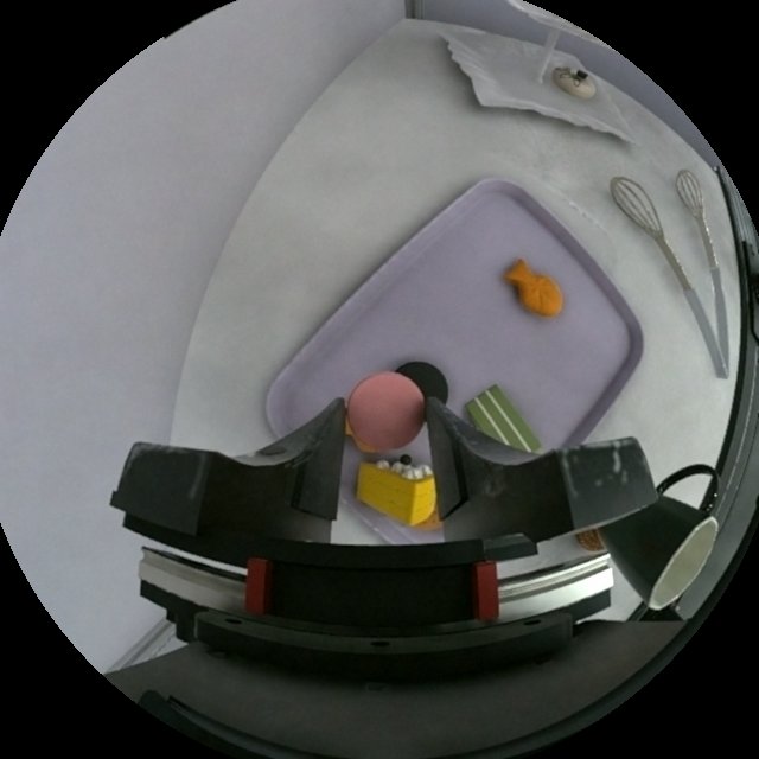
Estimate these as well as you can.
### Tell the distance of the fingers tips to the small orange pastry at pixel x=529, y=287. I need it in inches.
The gap is 5.8 inches.

